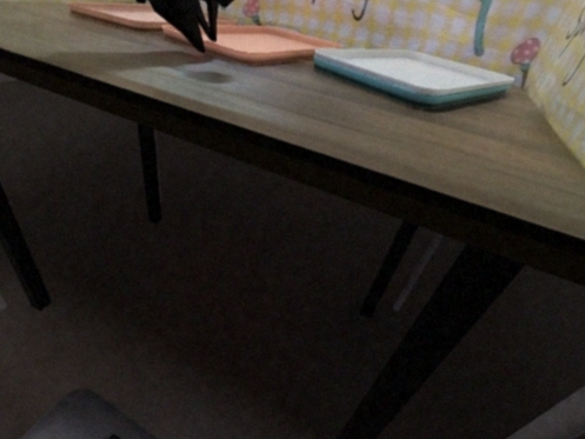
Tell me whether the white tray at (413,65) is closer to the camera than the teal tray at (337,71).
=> no
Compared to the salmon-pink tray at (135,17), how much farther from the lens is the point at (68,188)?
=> It's 65.9 cm deeper.
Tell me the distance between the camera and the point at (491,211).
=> About 24.3 cm from the camera.
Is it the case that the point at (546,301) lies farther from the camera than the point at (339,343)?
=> yes
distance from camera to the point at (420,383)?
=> I'd say 41.0 cm.
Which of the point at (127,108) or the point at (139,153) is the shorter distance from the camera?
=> The nearer one is the point at (127,108).
